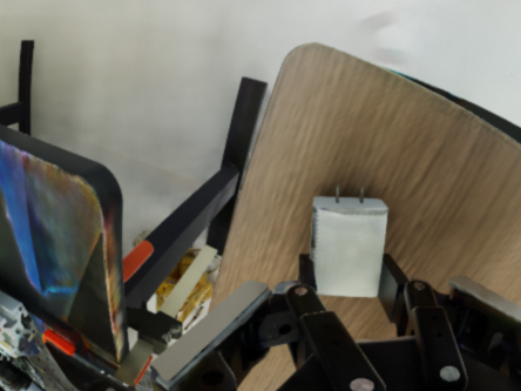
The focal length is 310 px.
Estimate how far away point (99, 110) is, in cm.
91.4
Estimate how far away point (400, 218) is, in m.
0.171
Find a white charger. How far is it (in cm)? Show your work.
Pixel: (347, 271)
Endpoints: (345, 295), (350, 197)
Apparent span = sqrt((350 - 345)^2 + (295 - 197)^2) = 98 px
Actual span ≈ 5.1 cm
Depth = focal length * actual span / apparent span = 310 * 5.1 / 98 = 16.1 cm
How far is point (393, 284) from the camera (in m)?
0.135
